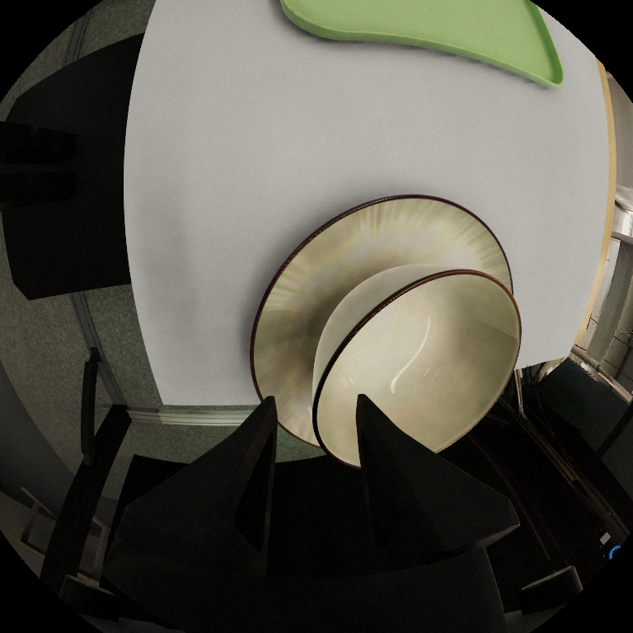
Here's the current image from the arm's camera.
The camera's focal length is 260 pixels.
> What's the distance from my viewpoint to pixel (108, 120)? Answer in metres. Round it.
0.32 metres.
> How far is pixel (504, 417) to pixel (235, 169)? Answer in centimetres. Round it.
146 centimetres.
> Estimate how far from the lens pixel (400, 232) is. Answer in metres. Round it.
0.13 metres.
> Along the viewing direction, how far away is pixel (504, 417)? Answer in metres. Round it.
1.02 metres.
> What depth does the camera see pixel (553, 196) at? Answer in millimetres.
155 millimetres.
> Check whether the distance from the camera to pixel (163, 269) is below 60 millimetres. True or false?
False.
